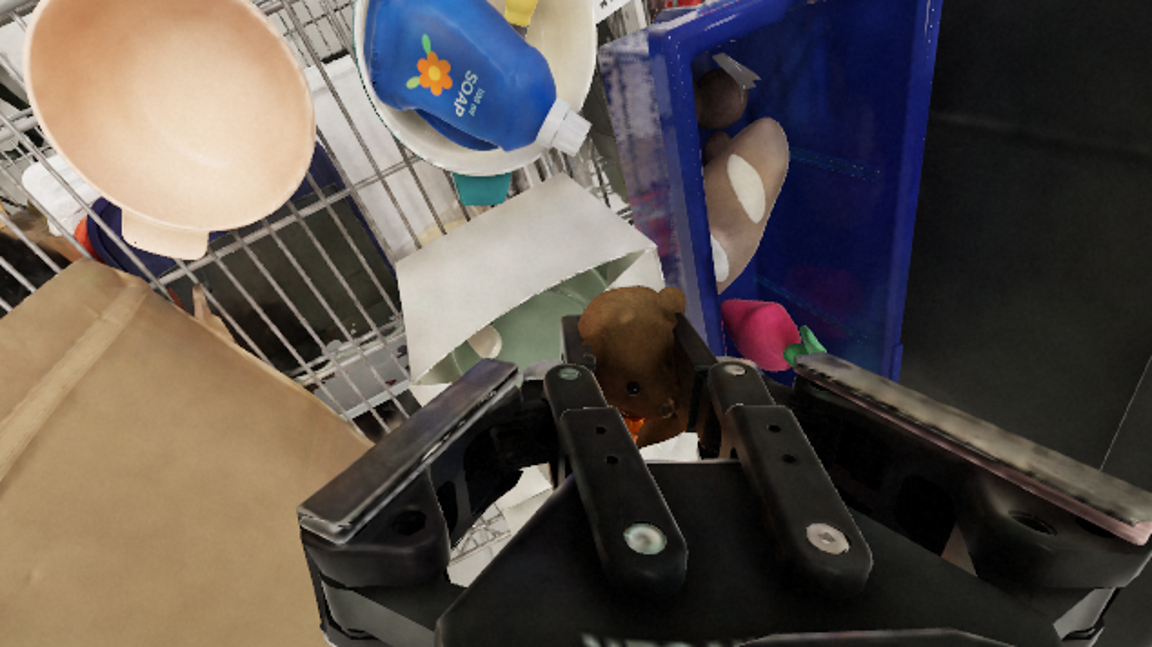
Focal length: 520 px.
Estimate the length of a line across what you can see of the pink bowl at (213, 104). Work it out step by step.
True size ≈ 12.0 cm
Edges: (65, 162), (274, 24)
Size in pixels = sqrt((274 - 65)^2 + (162 - 24)^2) = 250 px
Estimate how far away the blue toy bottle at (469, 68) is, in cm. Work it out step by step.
True size ≈ 12.3 cm
Edges: (367, 11), (586, 133)
Size in pixels = sqrt((586 - 367)^2 + (133 - 11)^2) = 251 px
Distance from the camera = focal length * true size / size in pixels = 520 * 12.3 / 251 = 25.5 cm
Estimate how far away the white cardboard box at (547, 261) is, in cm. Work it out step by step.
True size ≈ 13.9 cm
Edges: (405, 331), (628, 222)
Size in pixels = sqrt((628 - 405)^2 + (331 - 222)^2) = 248 px
Distance from the camera = focal length * true size / size in pixels = 520 * 13.9 / 248 = 29.1 cm
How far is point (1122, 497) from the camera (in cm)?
7.9
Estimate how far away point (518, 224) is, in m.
0.33
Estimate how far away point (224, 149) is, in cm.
30.6
